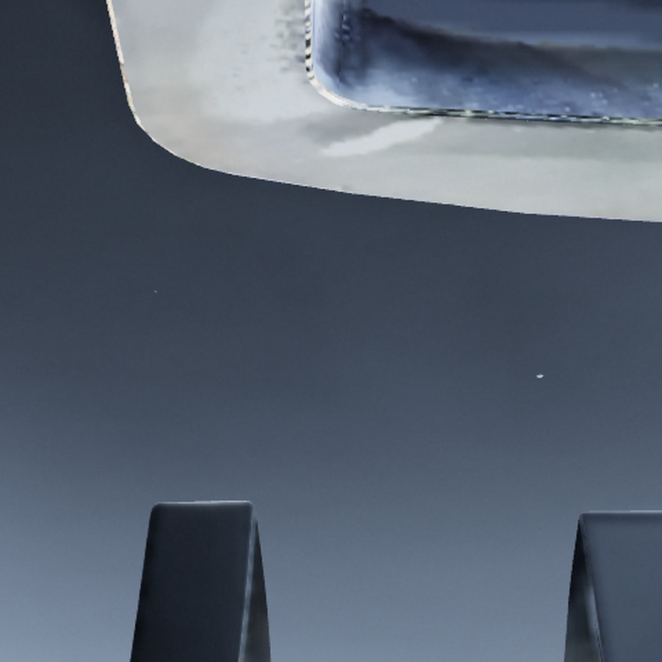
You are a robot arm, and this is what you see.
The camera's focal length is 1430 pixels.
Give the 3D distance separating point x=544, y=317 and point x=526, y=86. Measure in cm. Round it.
About 8 cm

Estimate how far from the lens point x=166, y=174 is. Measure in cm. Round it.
About 20 cm

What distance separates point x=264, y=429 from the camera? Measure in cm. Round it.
About 27 cm

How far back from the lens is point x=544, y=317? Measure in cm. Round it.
About 23 cm

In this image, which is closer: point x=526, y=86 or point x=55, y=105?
Point x=526, y=86

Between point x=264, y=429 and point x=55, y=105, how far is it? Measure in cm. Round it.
About 10 cm

